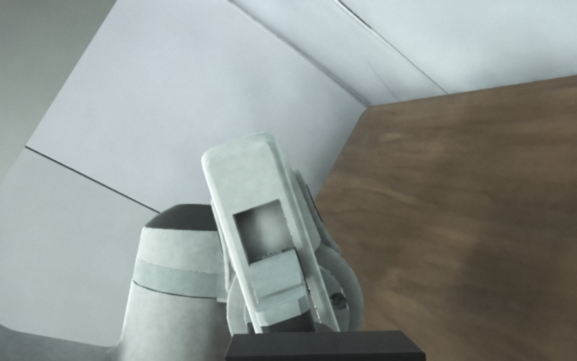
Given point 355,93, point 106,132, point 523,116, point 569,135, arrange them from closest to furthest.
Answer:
point 569,135
point 523,116
point 106,132
point 355,93

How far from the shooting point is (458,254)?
1.291 ft

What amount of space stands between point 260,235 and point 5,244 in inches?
23.08

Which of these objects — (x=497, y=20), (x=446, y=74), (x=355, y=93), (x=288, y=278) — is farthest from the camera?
(x=355, y=93)

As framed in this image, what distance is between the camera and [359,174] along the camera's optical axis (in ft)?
2.108

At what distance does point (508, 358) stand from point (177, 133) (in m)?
0.549

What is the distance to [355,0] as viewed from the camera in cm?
47.6

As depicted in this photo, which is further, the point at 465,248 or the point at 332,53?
the point at 332,53

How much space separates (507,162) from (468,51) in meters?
0.146

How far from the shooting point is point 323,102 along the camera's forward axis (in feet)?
2.402

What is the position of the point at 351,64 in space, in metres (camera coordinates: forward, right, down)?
(0.642, 0.106, -0.196)

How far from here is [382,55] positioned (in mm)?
564

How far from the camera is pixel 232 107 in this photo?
0.676 metres

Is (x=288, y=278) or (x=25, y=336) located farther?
(x=25, y=336)

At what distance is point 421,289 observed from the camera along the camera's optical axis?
0.412 meters

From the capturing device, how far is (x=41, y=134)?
1.919ft

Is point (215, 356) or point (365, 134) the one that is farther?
point (365, 134)

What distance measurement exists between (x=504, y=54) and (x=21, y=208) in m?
0.696

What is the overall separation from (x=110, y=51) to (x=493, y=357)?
64.2 cm

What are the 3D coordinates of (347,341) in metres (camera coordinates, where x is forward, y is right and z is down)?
(0.092, 0.014, 0.039)

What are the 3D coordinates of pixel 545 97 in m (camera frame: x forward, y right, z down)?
(0.402, 0.271, -0.088)

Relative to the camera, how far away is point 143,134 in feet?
2.074

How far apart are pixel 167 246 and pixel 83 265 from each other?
41.4 cm
